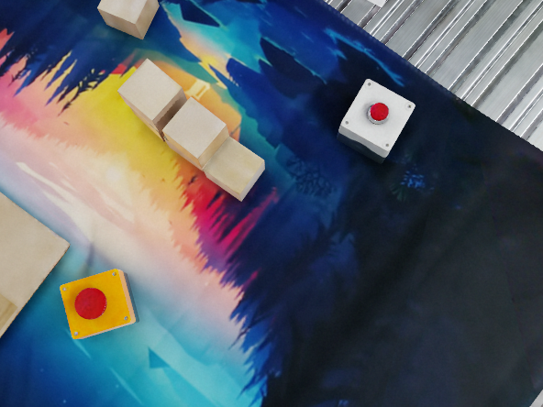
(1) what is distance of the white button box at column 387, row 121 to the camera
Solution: 39.6 inches
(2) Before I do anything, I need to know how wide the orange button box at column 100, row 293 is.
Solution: 3.6 inches
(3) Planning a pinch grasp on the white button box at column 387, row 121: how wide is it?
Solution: 2.8 inches
